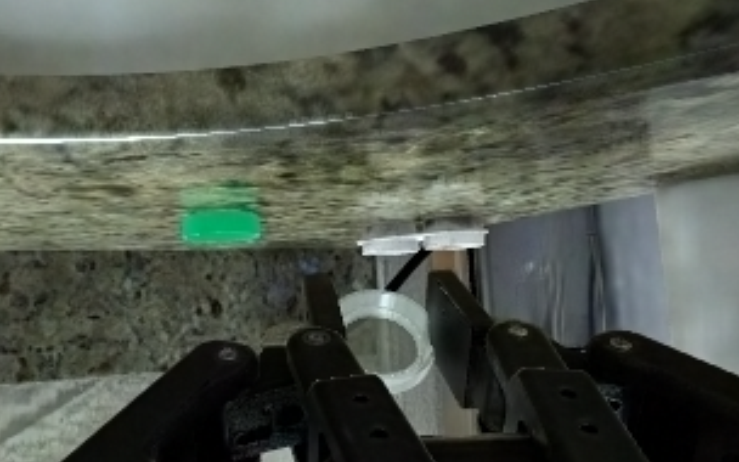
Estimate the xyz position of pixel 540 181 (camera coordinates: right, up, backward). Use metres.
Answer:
(0.055, 0.016, -0.214)

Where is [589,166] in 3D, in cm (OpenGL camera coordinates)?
(6.3, 1.8, -19.5)

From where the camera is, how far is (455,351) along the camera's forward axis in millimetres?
148

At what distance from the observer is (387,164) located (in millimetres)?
169

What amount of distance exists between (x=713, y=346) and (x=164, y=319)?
0.28m

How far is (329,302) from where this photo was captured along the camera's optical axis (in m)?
0.15

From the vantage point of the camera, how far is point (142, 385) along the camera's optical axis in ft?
1.19

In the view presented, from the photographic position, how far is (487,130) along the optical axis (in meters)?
0.14

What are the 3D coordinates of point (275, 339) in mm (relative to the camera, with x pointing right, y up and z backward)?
(-22, -25, -133)

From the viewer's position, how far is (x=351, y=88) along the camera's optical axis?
0.13 metres

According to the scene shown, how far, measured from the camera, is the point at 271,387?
0.379 ft

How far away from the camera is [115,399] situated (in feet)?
1.16

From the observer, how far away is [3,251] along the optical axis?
1.021ft

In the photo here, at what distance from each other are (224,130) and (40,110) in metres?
0.04
